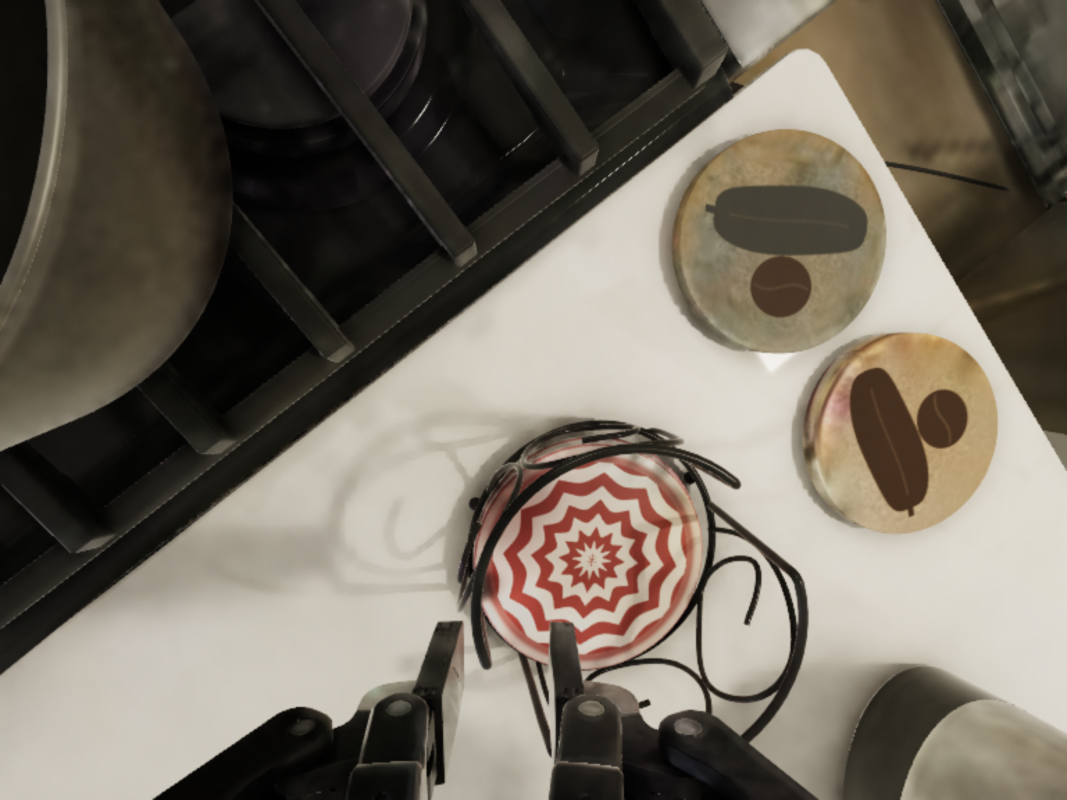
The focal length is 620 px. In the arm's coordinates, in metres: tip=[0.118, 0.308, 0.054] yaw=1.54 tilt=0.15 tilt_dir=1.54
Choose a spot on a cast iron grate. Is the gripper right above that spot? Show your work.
Cast iron grate: pixel (24, 472)
Going straight down, the gripper lands at: (482, 545)
Error right in the image ≈ -0.161 m
Error up in the image ≈ 0.039 m
Image right, in the arm's axes = (cos(yaw), sin(yaw)) = (cos(1.54), sin(1.54)) = (0.031, 1.000)
Image up, in the arm's axes = (-sin(yaw), cos(yaw)) = (-1.000, 0.031)
Move = error right × image right + error up × image up = -0.161 × (0.031, 1.000) + 0.039 × (-1.000, 0.031) = (-0.044, -0.160) m
Goal = tip + move = (0.118, 0.308) + (-0.044, -0.160) = (0.074, 0.148) m
Distance to move = √((-0.044)² + (-0.160)²) = 0.166 m
Lined up (within 0.02 m)? 0.166 ≥ 0.02, so no
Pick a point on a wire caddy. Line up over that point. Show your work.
Wire caddy: pixel (516, 504)
Going straight down, the gripper lands at: (482, 545)
Error right in the image ≈ 0.006 m
Error up in the image ≈ 0.035 m
Image right, in the arm's axes = (cos(yaw), sin(yaw)) = (cos(1.54), sin(1.54)) = (0.031, 1.000)
Image up, in the arm's axes = (-sin(yaw), cos(yaw)) = (-1.000, 0.031)
Move = error right × image right + error up × image up = 0.006 × (0.031, 1.000) + 0.035 × (-1.000, 0.031) = (-0.035, 0.007) m
Goal = tip + move = (0.118, 0.308) + (-0.035, 0.007) = (0.083, 0.315) m
Distance to move = √((-0.035)² + 0.007²) = 0.036 m
Lined up already (within 0.02 m)? 0.036 ≥ 0.02, so no
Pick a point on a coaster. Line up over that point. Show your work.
Coaster: pixel (899, 402)
Going straight down, the gripper lands at: (482, 545)
Error right in the image ≈ 0.196 m
Error up in the image ≈ 0.056 m
Image right, in the arm's axes = (cos(yaw), sin(yaw)) = (cos(1.54), sin(1.54)) = (0.031, 1.000)
Image up, in the arm's axes = (-sin(yaw), cos(yaw)) = (-1.000, 0.031)
Move = error right × image right + error up × image up = 0.196 × (0.031, 1.000) + 0.056 × (-1.000, 0.031) = (-0.050, 0.198) m
Goal = tip + move = (0.118, 0.308) + (-0.050, 0.198) = (0.068, 0.506) m
Distance to move = √((-0.050)² + 0.198²) = 0.204 m
Lined up already (within 0.02 m)? 0.204 ≥ 0.02, so no
